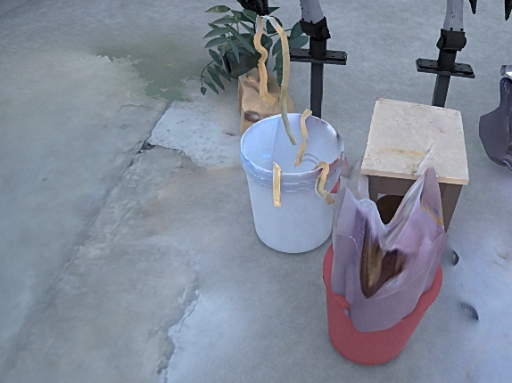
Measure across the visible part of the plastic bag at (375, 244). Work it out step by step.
Real size ~ 23.6 cm
Opposite edges: (332, 244), (445, 244)
Size in pixels = 445 - 332 = 113 px
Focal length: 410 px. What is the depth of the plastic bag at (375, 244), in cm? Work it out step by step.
Depth = focal length * real size / size in pixels = 410 * 23.6 / 113 = 85.6 cm
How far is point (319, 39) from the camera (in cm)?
136.2
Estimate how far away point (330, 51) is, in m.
1.443
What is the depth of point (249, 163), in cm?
112.6
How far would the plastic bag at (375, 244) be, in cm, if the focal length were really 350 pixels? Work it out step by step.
Depth = focal length * real size / size in pixels = 350 * 23.6 / 113 = 73.1 cm
